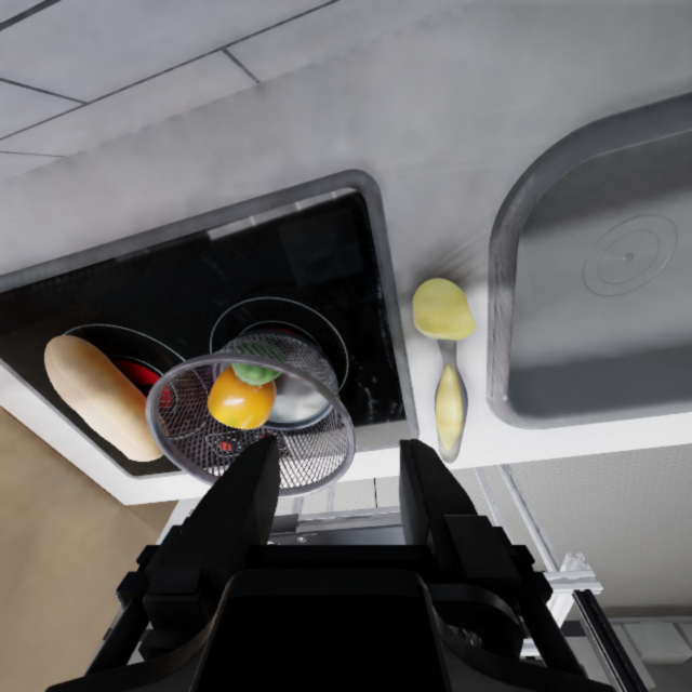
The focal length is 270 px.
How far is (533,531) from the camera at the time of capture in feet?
1.615

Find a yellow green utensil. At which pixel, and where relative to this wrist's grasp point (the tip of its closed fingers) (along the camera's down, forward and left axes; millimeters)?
(444, 309), offset (-63, 26, -53)

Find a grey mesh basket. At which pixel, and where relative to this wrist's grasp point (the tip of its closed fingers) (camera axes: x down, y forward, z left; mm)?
[307, 378], offset (-31, 9, 14)

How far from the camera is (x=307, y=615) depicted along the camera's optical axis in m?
0.033

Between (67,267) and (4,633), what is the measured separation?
11.01 inches

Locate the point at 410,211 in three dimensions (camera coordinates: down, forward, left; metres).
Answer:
(-0.066, 0.131, -0.032)

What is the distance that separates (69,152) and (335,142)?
0.122 metres

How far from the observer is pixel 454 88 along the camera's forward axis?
4.22 inches

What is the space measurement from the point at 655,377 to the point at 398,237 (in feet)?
0.742

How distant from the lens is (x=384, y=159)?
120 mm

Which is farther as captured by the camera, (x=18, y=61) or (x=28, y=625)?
(x=28, y=625)

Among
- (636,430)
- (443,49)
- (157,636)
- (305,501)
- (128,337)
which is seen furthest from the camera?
(305,501)

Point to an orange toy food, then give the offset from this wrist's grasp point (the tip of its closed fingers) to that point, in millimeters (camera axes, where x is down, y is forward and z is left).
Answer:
(238, 395), offset (-18, 39, 56)

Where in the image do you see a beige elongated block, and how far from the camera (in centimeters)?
(129, 431), 17.4 centimeters

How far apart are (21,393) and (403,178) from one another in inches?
12.34

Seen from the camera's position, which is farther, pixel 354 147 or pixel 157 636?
pixel 354 147

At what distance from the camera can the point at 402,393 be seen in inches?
7.35

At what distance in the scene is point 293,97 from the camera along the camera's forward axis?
111 millimetres

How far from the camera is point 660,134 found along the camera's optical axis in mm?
108

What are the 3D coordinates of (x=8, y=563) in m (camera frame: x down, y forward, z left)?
(0.168, 0.206, 0.261)

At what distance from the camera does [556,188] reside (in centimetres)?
17.5
